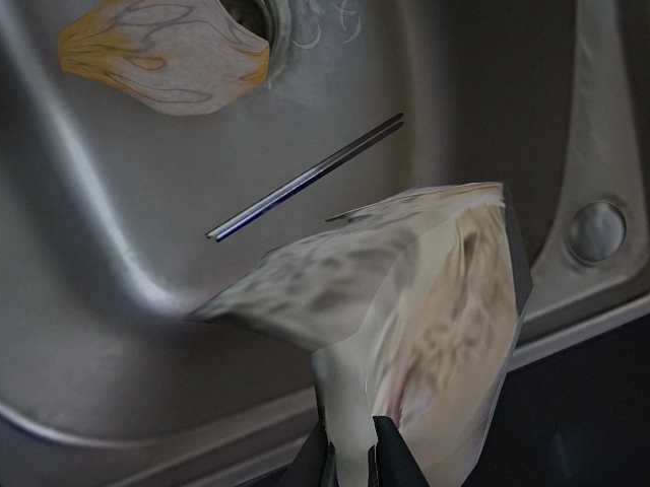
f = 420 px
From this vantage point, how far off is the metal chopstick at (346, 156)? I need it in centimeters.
38.6 centimeters
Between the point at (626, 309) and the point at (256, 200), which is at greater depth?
the point at (256, 200)
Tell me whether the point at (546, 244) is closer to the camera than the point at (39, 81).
yes
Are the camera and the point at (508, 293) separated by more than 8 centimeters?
yes
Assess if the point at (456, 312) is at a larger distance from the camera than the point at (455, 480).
no
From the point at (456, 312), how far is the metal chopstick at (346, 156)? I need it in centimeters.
26.7 centimeters
